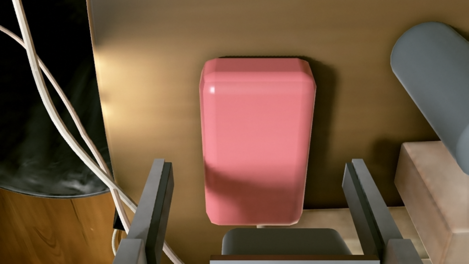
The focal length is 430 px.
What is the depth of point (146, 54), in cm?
17.7
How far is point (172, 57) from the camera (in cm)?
17.8
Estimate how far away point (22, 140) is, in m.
0.48
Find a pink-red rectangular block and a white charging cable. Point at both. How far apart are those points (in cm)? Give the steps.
Pink-red rectangular block: at (262, 181), depth ≈ 18.2 cm
White charging cable: at (107, 179), depth ≈ 20.7 cm
Difference in the image plane ≈ 7.3 cm
Depth difference = 20.7 − 18.2 = 2.5 cm
Total distance = √(difference in the image plane² + depth difference²) = √(7.3² + 2.5²) = 7.7 cm
